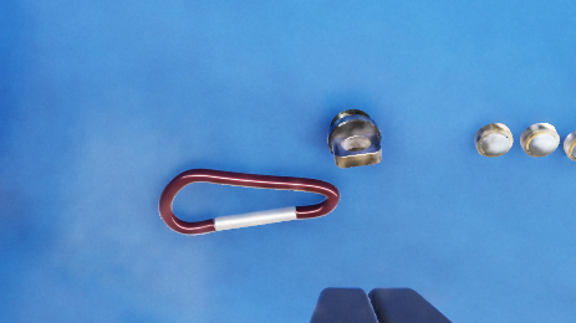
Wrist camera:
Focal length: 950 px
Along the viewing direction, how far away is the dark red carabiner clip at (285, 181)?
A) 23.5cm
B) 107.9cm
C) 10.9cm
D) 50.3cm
A) 23.5cm
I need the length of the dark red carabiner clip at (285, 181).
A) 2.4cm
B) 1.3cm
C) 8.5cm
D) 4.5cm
D) 4.5cm
